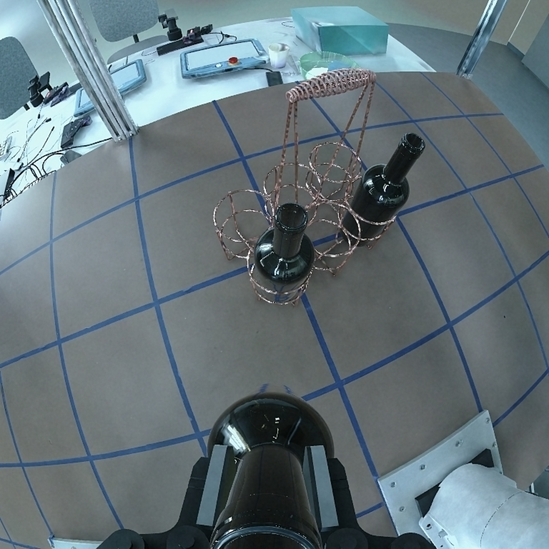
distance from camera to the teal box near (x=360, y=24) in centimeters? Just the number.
71.2
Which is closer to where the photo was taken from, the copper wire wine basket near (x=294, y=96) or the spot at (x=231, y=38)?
copper wire wine basket near (x=294, y=96)
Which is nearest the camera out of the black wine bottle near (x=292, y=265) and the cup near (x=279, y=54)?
black wine bottle
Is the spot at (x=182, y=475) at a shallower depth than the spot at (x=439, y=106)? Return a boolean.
True
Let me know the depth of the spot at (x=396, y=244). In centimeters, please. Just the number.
50.2
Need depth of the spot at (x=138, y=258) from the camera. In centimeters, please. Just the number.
49.6
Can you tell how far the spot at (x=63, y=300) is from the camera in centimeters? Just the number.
46.9
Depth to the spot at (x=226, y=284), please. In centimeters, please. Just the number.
47.9
